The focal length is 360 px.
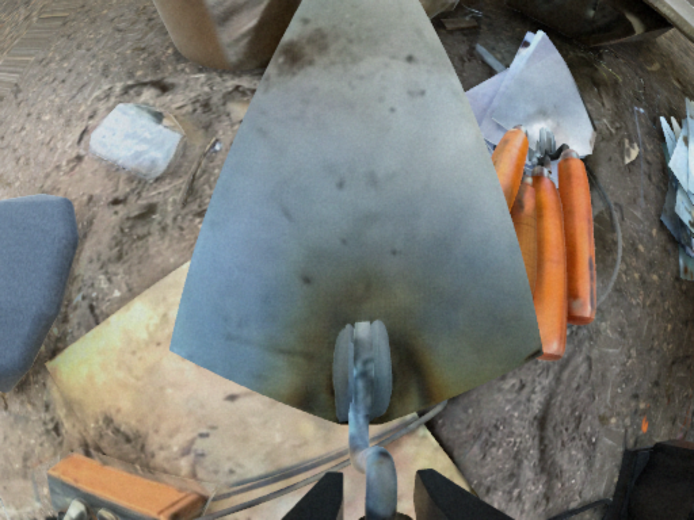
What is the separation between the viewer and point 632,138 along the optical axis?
0.34 metres

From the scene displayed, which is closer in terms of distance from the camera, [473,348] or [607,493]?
[473,348]

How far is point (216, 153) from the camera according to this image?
0.32 m

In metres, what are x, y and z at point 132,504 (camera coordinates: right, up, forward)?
(-0.171, -0.195, 0.199)

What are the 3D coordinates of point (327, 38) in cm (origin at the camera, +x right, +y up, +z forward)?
(-0.7, 7.9, 11.0)

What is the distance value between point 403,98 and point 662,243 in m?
0.42

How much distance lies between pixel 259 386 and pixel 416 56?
5.09 inches

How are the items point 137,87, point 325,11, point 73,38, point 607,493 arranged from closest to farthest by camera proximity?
point 325,11 → point 607,493 → point 137,87 → point 73,38

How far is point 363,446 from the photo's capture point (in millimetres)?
102

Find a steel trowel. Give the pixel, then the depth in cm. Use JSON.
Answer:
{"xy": [347, 130], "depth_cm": 11.2}

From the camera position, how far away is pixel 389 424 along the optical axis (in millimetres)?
261

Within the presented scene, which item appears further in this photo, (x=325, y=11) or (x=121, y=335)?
(x=121, y=335)

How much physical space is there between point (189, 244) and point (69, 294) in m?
0.15

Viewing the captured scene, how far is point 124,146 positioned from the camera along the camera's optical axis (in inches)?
12.11

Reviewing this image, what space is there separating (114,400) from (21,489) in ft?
0.77

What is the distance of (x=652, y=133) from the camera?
0.35 metres

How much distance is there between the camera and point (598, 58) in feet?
1.21

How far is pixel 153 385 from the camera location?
10.34 inches
